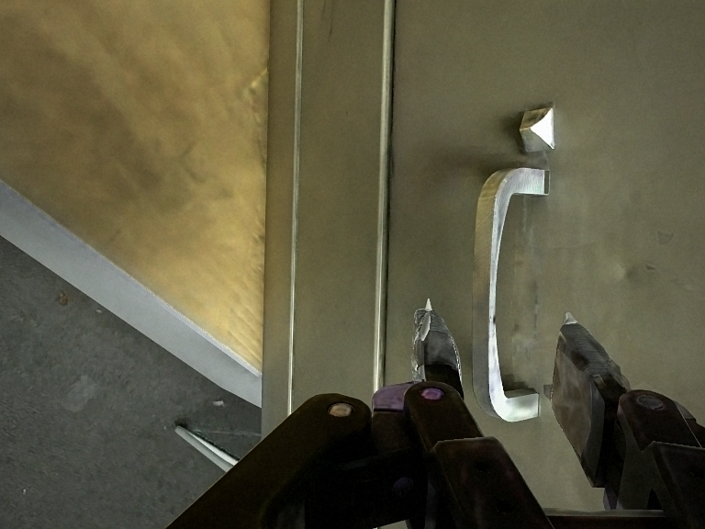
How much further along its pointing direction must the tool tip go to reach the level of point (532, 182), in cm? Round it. 7 centimeters
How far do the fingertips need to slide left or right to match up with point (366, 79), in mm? 40 millimeters left
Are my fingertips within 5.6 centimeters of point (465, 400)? no
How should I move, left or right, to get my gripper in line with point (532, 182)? right
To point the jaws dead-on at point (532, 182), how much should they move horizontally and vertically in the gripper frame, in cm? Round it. 2 centimeters right, 4 centimeters up
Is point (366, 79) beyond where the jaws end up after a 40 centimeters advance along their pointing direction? no
